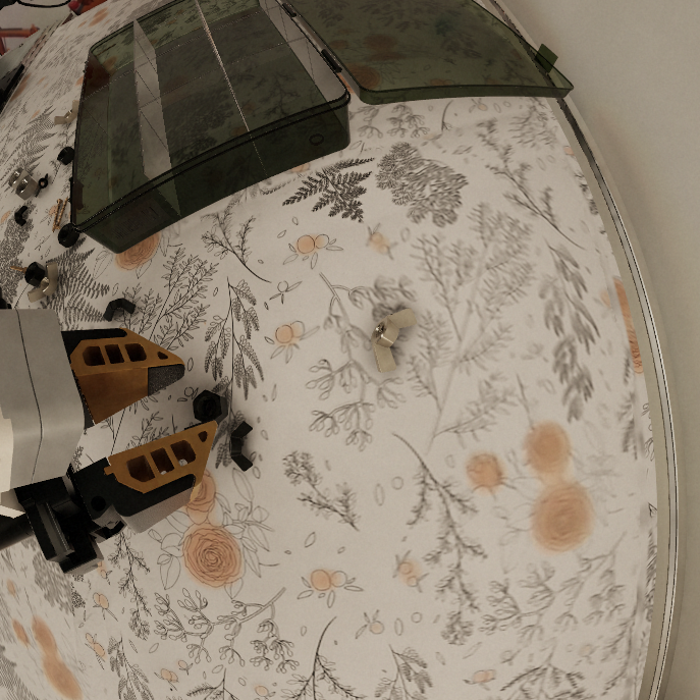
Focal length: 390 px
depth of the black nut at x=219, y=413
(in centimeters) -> 20cm.
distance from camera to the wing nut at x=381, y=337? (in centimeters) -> 20cm.
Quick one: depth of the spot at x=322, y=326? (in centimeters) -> 22cm.
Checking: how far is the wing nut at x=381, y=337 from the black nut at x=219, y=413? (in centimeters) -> 10cm.
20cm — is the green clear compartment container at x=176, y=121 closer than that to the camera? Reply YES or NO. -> NO.
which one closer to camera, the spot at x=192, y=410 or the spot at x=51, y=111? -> The spot at x=192, y=410.
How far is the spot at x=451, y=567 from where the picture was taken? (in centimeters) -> 18cm.
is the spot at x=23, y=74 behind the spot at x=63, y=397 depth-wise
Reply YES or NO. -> YES.
